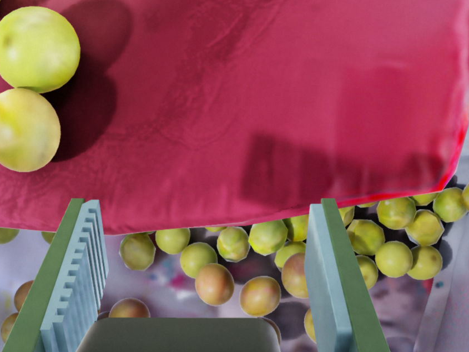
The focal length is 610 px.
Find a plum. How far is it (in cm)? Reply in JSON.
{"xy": [26, 146], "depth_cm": 21.9}
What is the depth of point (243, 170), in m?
0.213
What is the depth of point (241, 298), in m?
0.512
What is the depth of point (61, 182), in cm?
24.7
